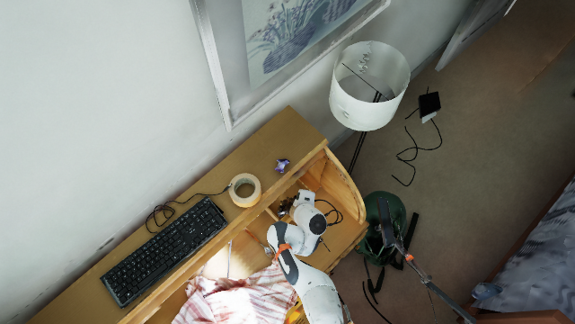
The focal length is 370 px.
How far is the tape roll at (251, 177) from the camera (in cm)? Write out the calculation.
True size ≈ 12.3 cm
Edges: (238, 175), (253, 205)
Size in the image = sqrt((253 - 238)^2 + (205 - 175)^2) = 34 px
Depth = focal length * true size / size in the image = 370 * 12.3 / 34 = 133.9 cm
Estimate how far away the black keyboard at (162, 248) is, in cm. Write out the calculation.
True size ≈ 13.5 cm
Edges: (153, 236), (176, 266)
Size in the image = sqrt((176 - 153)^2 + (266 - 236)^2) = 38 px
Depth = focal length * true size / size in the image = 370 * 13.5 / 38 = 131.4 cm
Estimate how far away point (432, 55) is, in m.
2.914
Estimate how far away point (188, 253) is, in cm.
131.6
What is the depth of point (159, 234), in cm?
133.4
